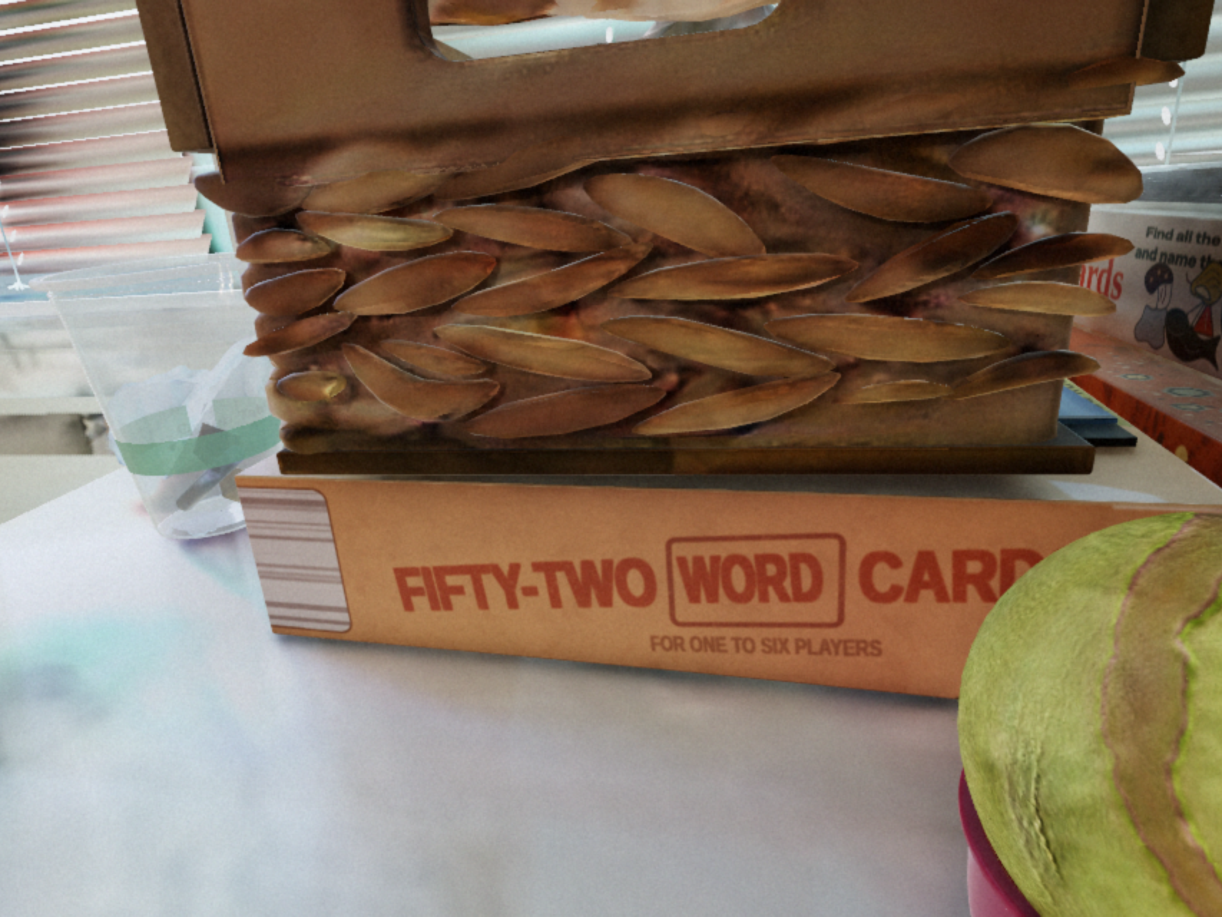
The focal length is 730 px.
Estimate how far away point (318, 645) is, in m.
0.228
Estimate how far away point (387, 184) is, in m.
0.150
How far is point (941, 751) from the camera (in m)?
0.168
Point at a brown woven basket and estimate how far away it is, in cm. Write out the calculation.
Pixel: (798, 156)
Edge pixels: (235, 237), (1124, 237)
Size in pixels = 1124 − 235 = 889 px
True size ≈ 17.6 cm
Distance from the camera = focal length × true size ÷ size in pixels = 730 × 17.6 ÷ 889 = 14.5 cm
